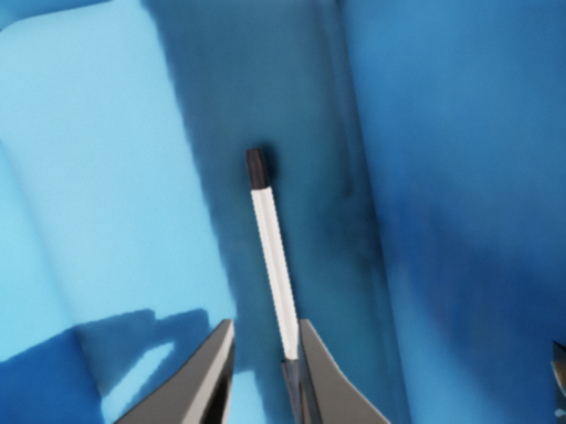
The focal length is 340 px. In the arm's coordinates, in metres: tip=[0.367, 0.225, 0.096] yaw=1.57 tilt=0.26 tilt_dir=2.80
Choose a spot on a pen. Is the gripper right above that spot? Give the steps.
Pen: at (276, 252)
Where the gripper would land: (262, 282)
Gap right in the image: about 0.006 m
Gap up in the image: about 0.016 m
Image right, in the arm's axes = (cos(yaw), sin(yaw)) = (cos(1.57), sin(1.57)) = (0.001, 1.000)
Image up, in the arm's axes = (-sin(yaw), cos(yaw)) = (-1.000, 0.001)
Move = gap right * image right + gap up * image up = 0.006 * (0.001, 1.000) + 0.016 * (-1.000, 0.001) = (-0.016, 0.006) m
New position = tip + move = (0.367, 0.225) + (-0.016, 0.006) = (0.351, 0.231) m
Length of the move = sqrt((-0.016)^2 + 0.006^2) = 0.017 m
Lined up (within 0.02 m)? 0.017 < 0.02, so yes
